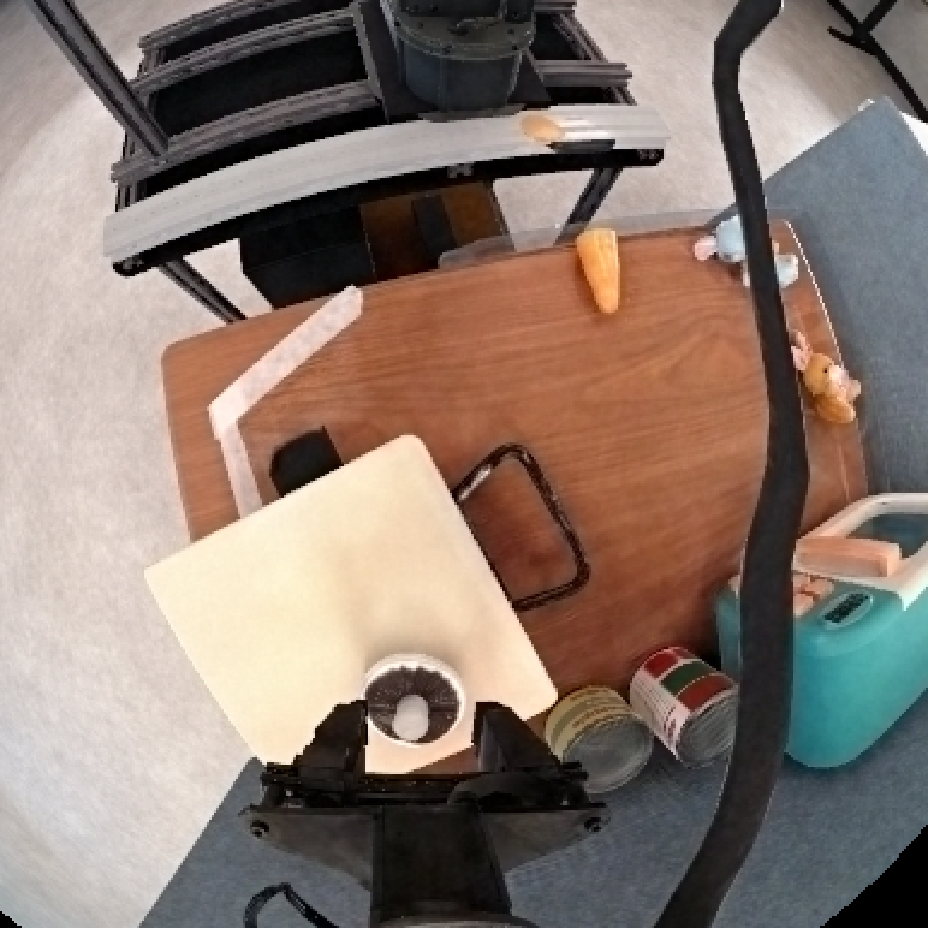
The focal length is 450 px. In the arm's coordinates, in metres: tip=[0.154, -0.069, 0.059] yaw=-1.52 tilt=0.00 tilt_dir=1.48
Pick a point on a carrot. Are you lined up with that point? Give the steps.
Carrot: at (597, 241)
Going straight down, the gripper lands at: (422, 686)
Offset right in the picture ≈ 0.123 m
Offset up in the picture ≈ 0.254 m
Picture right, in the arm's axes = (cos(yaw), sin(yaw)) = (cos(-1.52), sin(-1.52)) = (0.051, -0.999)
Picture up, in the arm's axes = (-sin(yaw), cos(yaw)) = (0.999, 0.051)
Move = offset right * picture right + offset up * picture up = 0.123 * (0.051, -0.999) + 0.254 * (0.999, 0.051) = (0.260, -0.110) m
Target = tip + move = (0.154, -0.069) + (0.260, -0.110) = (0.414, -0.179) m
Length of the move = sqrt(0.260^2 + (-0.110)^2) = 0.282 m
Lined up (within 0.02 m)? 0.282 >= 0.02, so no
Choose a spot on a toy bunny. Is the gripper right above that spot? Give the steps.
Toy bunny: at (825, 376)
Going straight down, the gripper lands at: (422, 686)
Offset right in the picture ≈ 0.343 m
Offset up in the picture ≈ 0.163 m
Picture right, in the arm's axes = (cos(yaw), sin(yaw)) = (cos(-1.52), sin(-1.52)) = (0.051, -0.999)
Picture up, in the arm's axes = (-sin(yaw), cos(yaw)) = (0.999, 0.051)
Move = offset right * picture right + offset up * picture up = 0.343 * (0.051, -0.999) + 0.163 * (0.999, 0.051) = (0.180, -0.334) m
Target = tip + move = (0.154, -0.069) + (0.180, -0.334) = (0.334, -0.403) m
Length of the move = sqrt(0.180^2 + (-0.334)^2) = 0.379 m
Lined up (within 0.02 m)? 0.379 >= 0.02, so no
